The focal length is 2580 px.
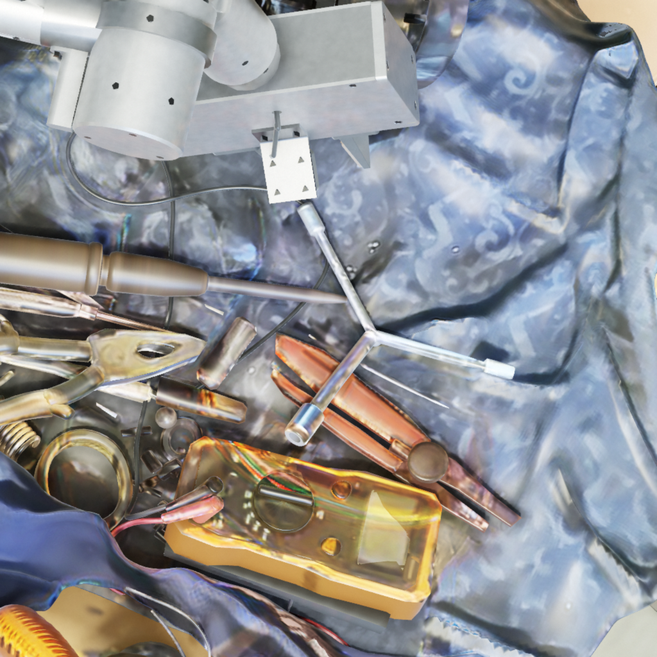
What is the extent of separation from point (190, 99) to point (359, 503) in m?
0.379

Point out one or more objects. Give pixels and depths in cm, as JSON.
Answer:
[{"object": "red handled pliers", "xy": [357, 395], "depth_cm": 155.3}, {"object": "beige pliers", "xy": [109, 371], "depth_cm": 152.7}, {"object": "short metallic cylinder", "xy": [231, 346], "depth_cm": 154.0}, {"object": "screwdriver", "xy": [66, 255], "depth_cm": 153.9}, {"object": "orange multimeter", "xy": [371, 557], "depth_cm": 150.1}, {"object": "brown cylinder", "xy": [206, 403], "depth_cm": 154.3}]

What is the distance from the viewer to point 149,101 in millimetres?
1195

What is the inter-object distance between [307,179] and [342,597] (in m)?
0.254

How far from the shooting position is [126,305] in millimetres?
1568

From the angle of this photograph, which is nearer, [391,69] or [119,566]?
[391,69]

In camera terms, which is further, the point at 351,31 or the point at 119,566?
the point at 119,566

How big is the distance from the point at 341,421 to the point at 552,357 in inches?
5.45

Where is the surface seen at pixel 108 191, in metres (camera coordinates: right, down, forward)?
(-0.135, -0.084, 1.585)

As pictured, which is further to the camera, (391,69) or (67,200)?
(67,200)

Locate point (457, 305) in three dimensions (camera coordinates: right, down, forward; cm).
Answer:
(7.9, -1.4, 158.4)

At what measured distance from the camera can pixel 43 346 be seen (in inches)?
60.05

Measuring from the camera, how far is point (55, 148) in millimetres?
1588

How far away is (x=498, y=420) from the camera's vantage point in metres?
1.563

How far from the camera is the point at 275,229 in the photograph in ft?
5.203

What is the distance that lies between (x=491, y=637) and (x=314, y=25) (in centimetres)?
40.2

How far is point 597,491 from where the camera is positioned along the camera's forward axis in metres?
1.561

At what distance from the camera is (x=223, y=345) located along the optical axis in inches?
60.65
